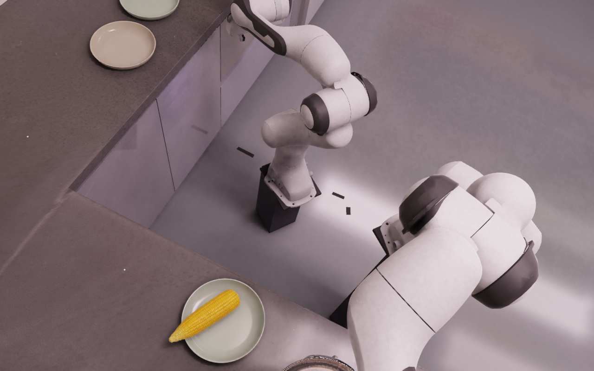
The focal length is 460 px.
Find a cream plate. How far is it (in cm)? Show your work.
Position in the image: (126, 40)
Edge pixels: (90, 45), (155, 45)
Apparent span = 155 - 90 = 65 px
Real span: about 19.8 cm
Distance from the camera = focal length * real span / apparent span = 460 * 19.8 / 65 = 140.1 cm
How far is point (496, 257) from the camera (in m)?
0.62
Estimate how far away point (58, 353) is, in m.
1.04
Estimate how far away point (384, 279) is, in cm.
57.9
